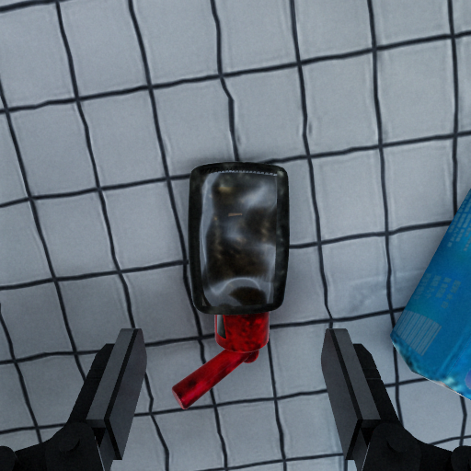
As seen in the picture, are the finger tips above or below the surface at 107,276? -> below
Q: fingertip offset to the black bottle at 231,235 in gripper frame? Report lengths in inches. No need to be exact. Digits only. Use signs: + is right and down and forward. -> +0, -1, +2
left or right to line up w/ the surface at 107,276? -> left
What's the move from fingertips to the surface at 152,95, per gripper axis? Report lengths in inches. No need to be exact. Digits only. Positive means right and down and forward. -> -2, -3, +4
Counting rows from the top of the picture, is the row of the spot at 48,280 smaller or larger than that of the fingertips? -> smaller
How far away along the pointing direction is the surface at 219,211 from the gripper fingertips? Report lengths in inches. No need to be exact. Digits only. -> 2
